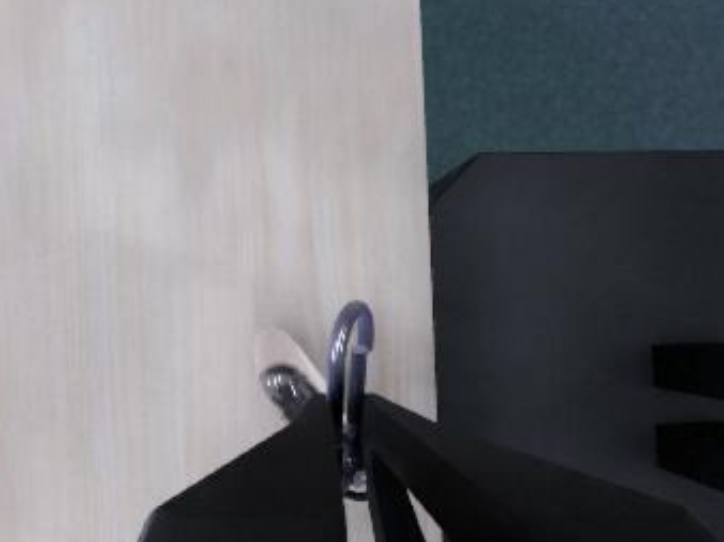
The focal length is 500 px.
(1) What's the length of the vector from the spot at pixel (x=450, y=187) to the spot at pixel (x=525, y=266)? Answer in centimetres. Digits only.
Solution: 12.7
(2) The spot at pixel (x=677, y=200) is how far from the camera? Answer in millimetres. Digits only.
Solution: 670
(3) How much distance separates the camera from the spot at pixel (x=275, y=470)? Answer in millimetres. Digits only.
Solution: 58
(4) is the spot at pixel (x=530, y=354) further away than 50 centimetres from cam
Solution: Yes.
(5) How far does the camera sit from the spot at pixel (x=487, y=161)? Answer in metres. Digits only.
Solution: 0.617
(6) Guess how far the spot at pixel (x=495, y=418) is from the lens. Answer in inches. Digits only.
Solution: 23.5
